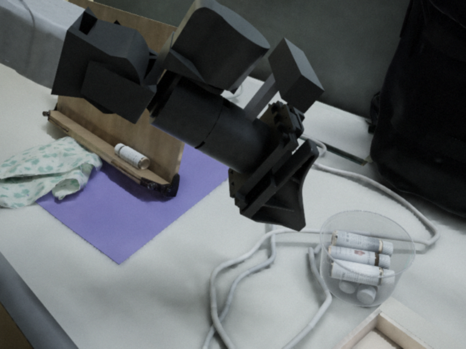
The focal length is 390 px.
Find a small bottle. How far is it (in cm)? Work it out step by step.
Pixel: (377, 246)
Edges: (331, 237), (393, 249)
Size in pixels = sqrt((393 - 331)**2 + (249 - 237)**2) = 63 px
True size ~ 8.0 cm
Depth = focal length * true size / size in pixels = 390 * 8.0 / 63 = 49.5 cm
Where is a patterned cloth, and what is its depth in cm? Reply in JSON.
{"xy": [25, 170], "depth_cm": 68.9}
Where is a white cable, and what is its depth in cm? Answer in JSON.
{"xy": [273, 255], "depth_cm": 55.2}
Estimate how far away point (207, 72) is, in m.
0.320
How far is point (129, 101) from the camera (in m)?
0.319
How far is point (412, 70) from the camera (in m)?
0.657
